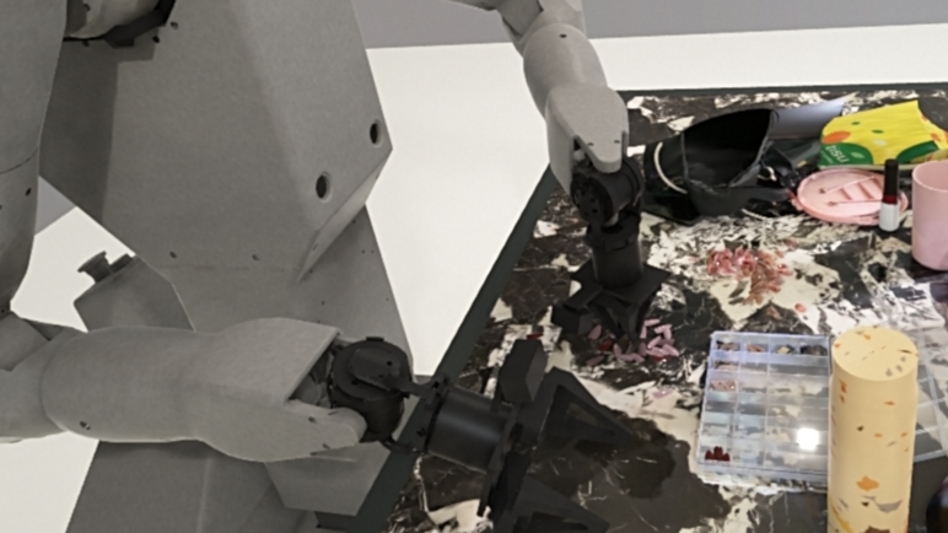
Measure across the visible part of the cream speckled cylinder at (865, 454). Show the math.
Actual size ≈ 6.4 cm
Opposite edges: (829, 454), (913, 455)
Size in the image = sqrt((913 - 829)^2 + (455 - 454)^2) = 84 px
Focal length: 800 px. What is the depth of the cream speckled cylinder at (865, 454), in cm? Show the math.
Depth = focal length * actual size / size in the image = 800 * 6.4 / 84 = 61.0 cm
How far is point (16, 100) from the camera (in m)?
0.623
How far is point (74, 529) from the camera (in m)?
1.014
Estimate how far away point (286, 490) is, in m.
1.063
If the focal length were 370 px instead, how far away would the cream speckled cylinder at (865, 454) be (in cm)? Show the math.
Depth = focal length * actual size / size in the image = 370 * 6.4 / 84 = 28.2 cm
